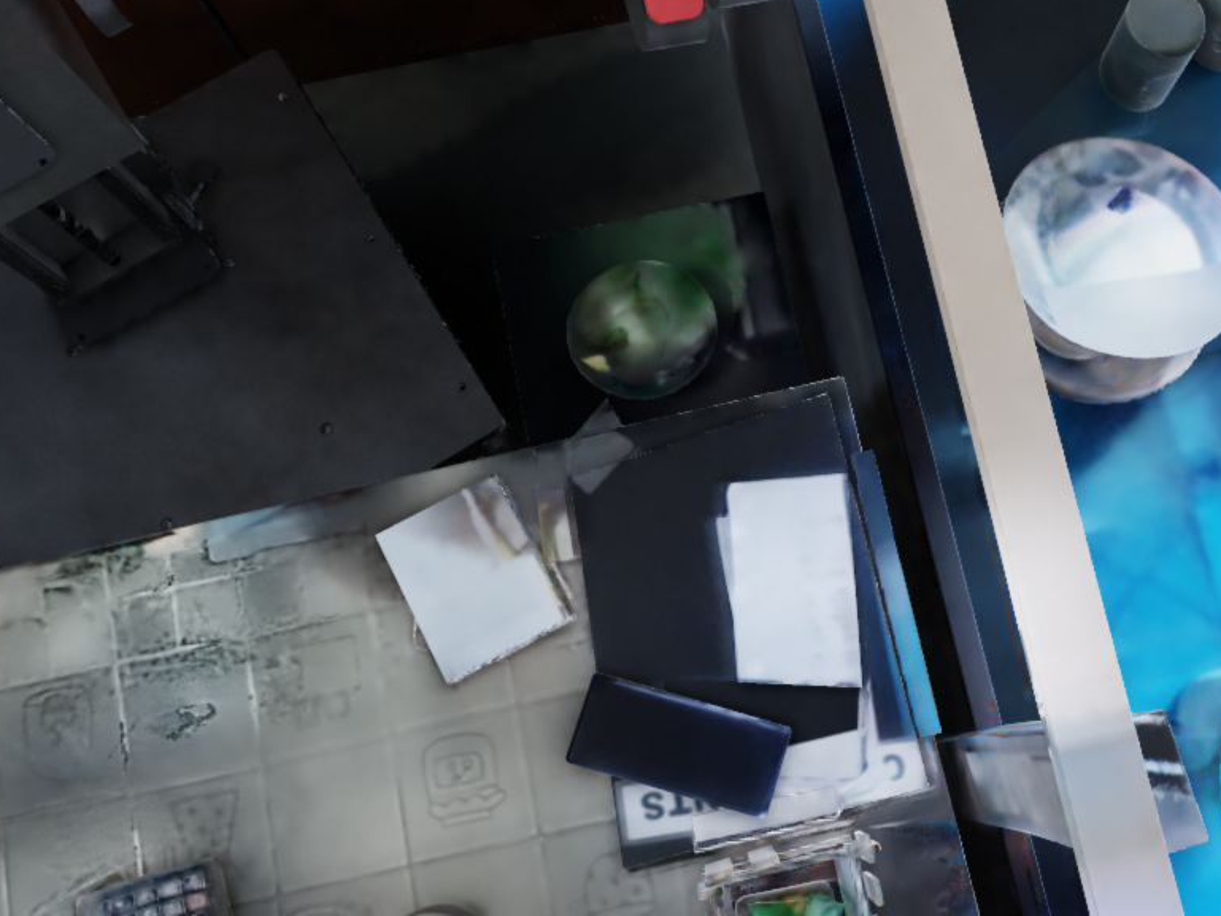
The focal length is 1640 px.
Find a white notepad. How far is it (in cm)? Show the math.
Location: (473, 558)
Edges: (435, 503), (511, 652)
Size in pixels = √((511 - 435)² + (652 - 503)²) = 167 px
Real size ≈ 13.1 cm
Distance from the camera = focal length · real size / size in pixels = 1640 · 13.1 / 167 = 128.6 cm
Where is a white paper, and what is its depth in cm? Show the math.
Location: (781, 624)
Edges: (779, 478), (793, 684)
Size in pixels = √((793 - 779)² + (684 - 478)²) = 206 px
Real size ≈ 16.1 cm
Distance from the camera = focal length · real size / size in pixels = 1640 · 16.1 / 206 = 128.2 cm
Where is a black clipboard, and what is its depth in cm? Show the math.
Location: (670, 608)
Edges: (595, 666), (879, 594)
Size in pixels = √((879 - 595)² + (666 - 594)²) = 293 px
Real size ≈ 22.8 cm
Distance from the camera = focal length · real size / size in pixels = 1640 · 22.8 / 293 = 127.6 cm
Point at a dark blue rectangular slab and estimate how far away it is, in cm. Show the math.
Location: (637, 743)
Edges: (579, 716), (779, 774)
Size in pixels = √((779 - 579)² + (774 - 716)²) = 208 px
Real size ≈ 15.8 cm
Distance from the camera = focal length · real size / size in pixels = 1640 · 15.8 / 208 = 124.6 cm
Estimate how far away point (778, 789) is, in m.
1.249
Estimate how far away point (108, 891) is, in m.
1.205
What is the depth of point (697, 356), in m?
1.635
